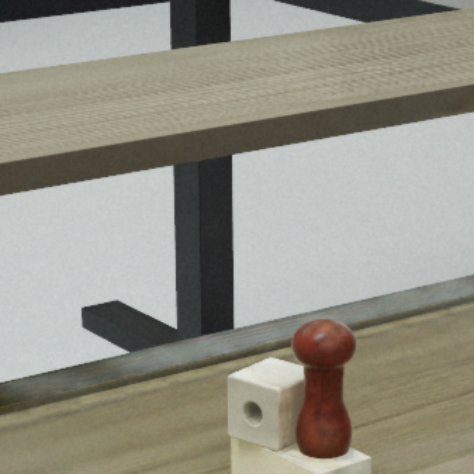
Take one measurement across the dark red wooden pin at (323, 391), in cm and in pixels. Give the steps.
Actual span ≈ 6.0 cm
Opposite edges: (323, 319), (323, 458)
Apparent span = 458 - 319 = 139 px
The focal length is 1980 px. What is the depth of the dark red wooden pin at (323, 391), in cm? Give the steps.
Depth = focal length · actual span / apparent span = 1980 · 6.0 / 139 = 85.5 cm
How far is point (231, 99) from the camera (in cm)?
104.4
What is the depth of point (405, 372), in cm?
103.2
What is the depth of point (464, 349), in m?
1.06
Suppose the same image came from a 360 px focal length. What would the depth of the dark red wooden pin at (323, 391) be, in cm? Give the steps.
Depth = focal length · actual span / apparent span = 360 · 6.0 / 139 = 15.5 cm
